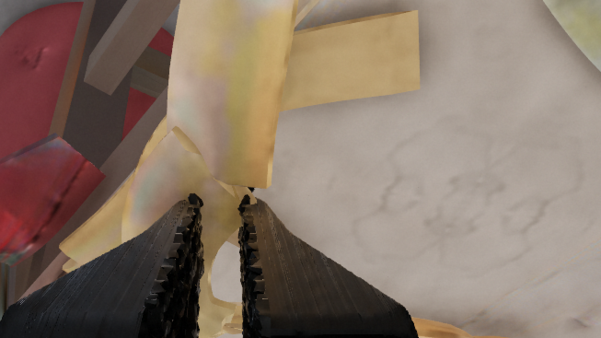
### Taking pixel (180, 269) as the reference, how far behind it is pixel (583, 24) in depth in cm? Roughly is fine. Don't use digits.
Eight centimetres

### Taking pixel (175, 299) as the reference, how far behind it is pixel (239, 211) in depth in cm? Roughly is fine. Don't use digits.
Four centimetres

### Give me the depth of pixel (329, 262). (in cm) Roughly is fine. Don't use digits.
Twelve centimetres

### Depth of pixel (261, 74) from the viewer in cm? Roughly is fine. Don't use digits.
Fourteen centimetres

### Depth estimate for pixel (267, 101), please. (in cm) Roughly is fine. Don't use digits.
Fourteen centimetres

